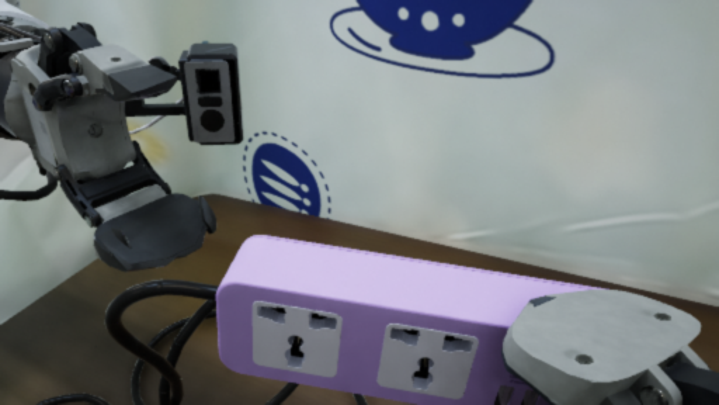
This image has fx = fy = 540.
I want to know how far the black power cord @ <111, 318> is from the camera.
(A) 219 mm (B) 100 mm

A

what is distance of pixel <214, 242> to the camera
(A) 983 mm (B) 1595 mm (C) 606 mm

C

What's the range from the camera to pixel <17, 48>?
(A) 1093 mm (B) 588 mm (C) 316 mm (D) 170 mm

C

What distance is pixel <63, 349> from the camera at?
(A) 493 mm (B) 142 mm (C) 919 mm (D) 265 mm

A

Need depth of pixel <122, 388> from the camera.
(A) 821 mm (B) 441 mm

B

